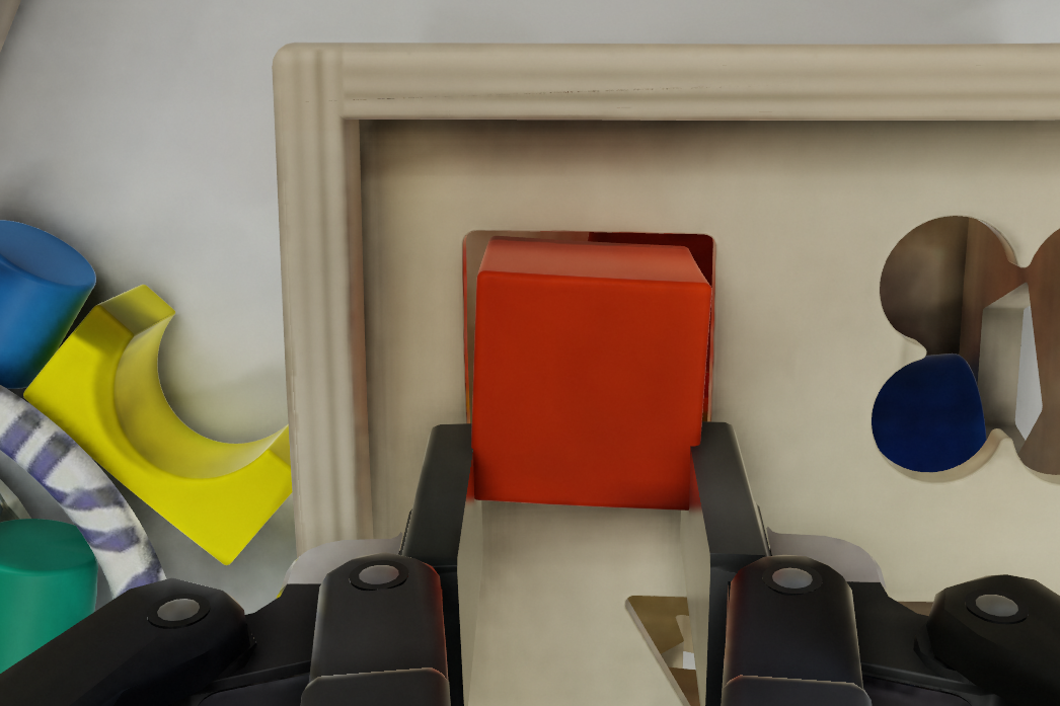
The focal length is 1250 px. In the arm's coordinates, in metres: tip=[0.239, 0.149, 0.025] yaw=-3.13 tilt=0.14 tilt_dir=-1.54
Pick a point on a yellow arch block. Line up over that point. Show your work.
Yellow arch block: at (218, 484)
Going straight down, the gripper lands at: (584, 354)
Offset right in the picture: about -0.084 m
Offset up in the picture: about -0.037 m
Picture right, in the arm's axes = (cos(yaw), sin(yaw)) = (cos(-3.13), sin(-3.13)) = (-1.000, -0.012)
Picture up, in the arm's axes = (-sin(yaw), cos(yaw)) = (0.012, -1.000)
Move = offset right * picture right + offset up * picture up = -0.084 * (-1.000, -0.012) + (-0.037) * (0.012, -1.000) = (0.084, 0.038) m
Target = tip + move = (0.239, 0.149) + (0.084, 0.038) = (0.323, 0.187) m
Length of the move = sqrt(0.084^2 + 0.038^2) = 0.092 m
Lined up before moving (within 0.02 m)? 0.092 >= 0.02, so no
